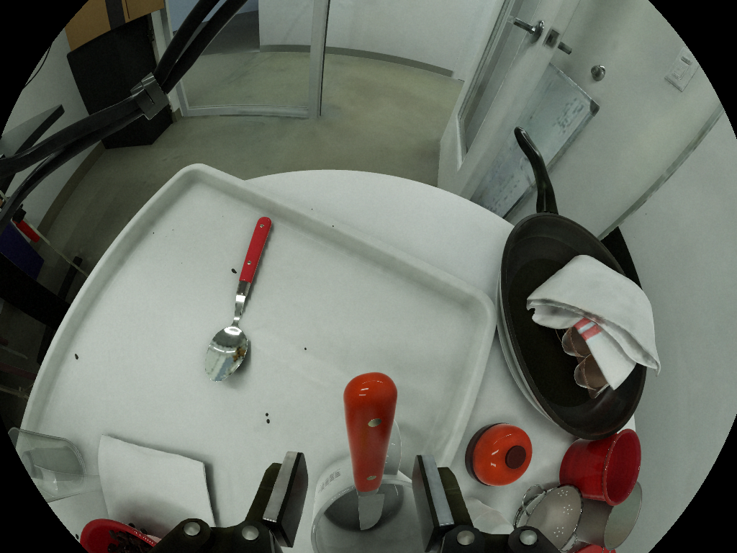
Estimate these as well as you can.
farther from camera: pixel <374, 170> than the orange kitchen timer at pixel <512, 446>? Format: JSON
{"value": true}

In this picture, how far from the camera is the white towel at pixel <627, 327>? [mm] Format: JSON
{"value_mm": 194}

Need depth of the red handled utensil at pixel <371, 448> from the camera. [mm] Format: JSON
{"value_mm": 87}

